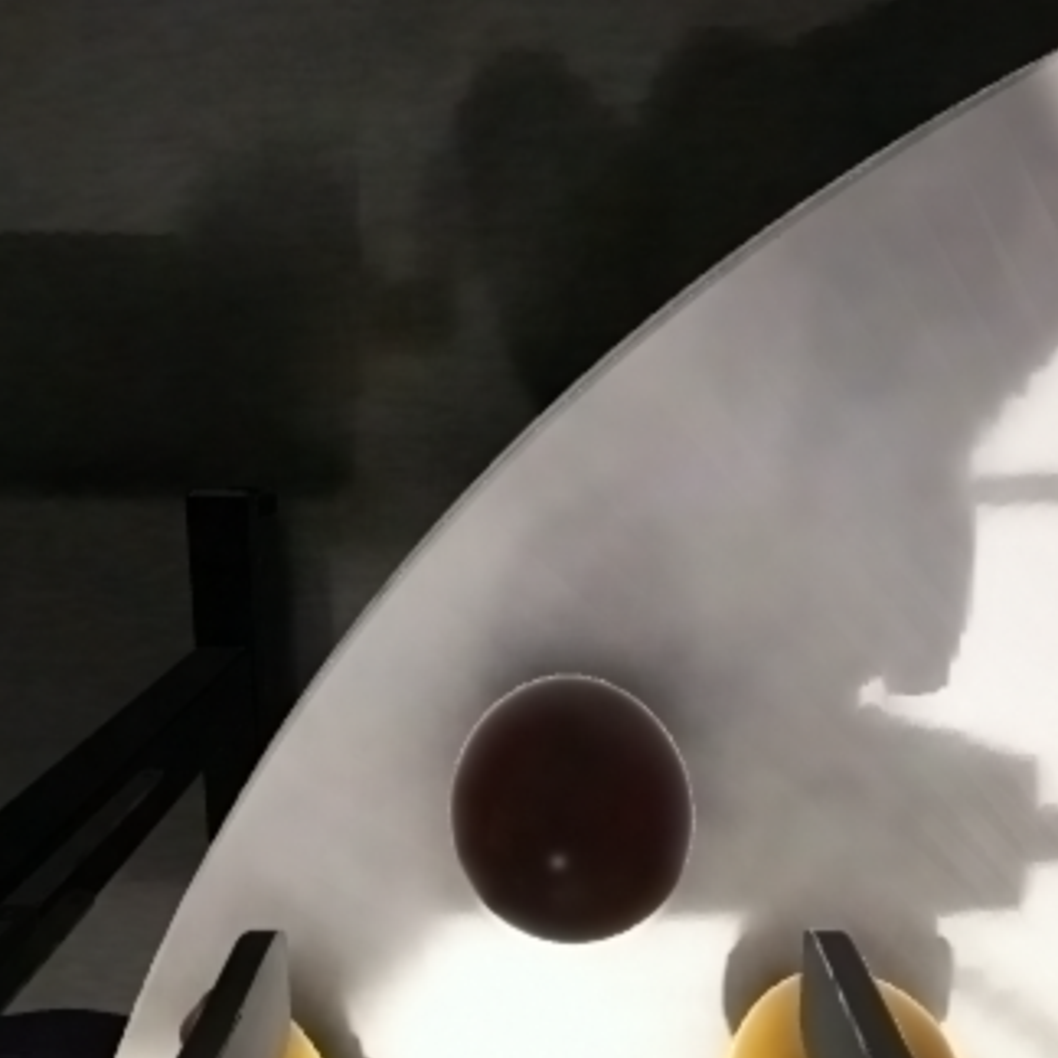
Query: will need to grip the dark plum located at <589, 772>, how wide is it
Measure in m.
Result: ~0.050 meters.
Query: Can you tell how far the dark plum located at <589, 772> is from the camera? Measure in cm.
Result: ~14.5 centimeters.
